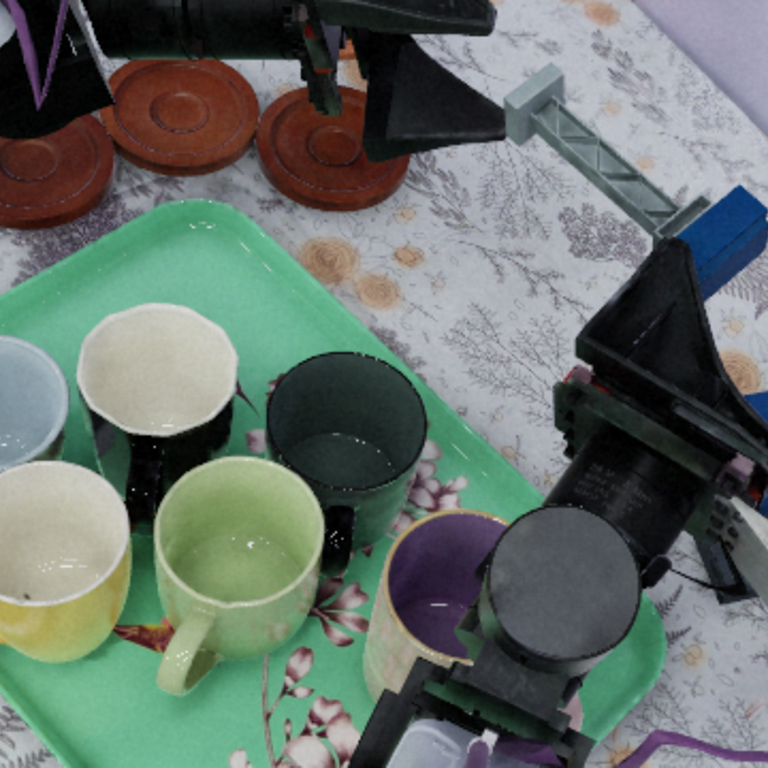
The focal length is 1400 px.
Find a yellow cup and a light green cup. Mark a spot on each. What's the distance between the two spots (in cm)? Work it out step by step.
Yellow cup: at (60, 581), depth ≈ 78.5 cm
Light green cup: at (216, 572), depth ≈ 80.6 cm
Offset across the image ≈ 8.2 cm
Depth offset = 80.6 - 78.5 = 2.1 cm
Total distance = √(offset across the image² + depth offset²) = √(8.2² + 2.1²) = 8.5 cm
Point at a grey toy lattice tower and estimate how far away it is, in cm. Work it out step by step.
Position in the image: (638, 201)
Edges: (516, 88), (682, 231)
Span in the image = √((682 - 516)² + (231 - 88)²) = 219 px
Real span ≈ 11.0 cm
Depth = focal length × real span / span in the image = 1400 × 11.0 / 219 = 70.3 cm
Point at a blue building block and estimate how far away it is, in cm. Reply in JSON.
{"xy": [717, 242], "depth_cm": 64.9}
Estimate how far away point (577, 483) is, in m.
0.595
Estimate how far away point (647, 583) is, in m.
0.522
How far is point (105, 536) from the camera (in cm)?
76.1
